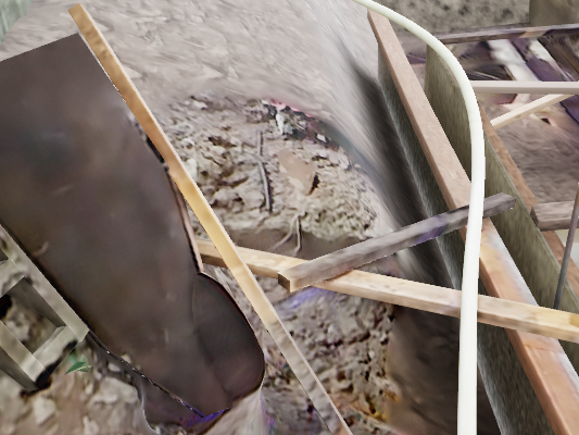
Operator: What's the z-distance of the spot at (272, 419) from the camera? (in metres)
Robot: The z-distance from the camera to the spot at (272, 419) is 1.1 meters.
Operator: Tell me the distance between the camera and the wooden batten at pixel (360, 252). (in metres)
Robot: From where the picture was taken, the wooden batten at pixel (360, 252) is about 1.0 meters away.
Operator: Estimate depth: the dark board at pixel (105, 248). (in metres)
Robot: The camera is separated from the dark board at pixel (105, 248) by 0.9 meters.
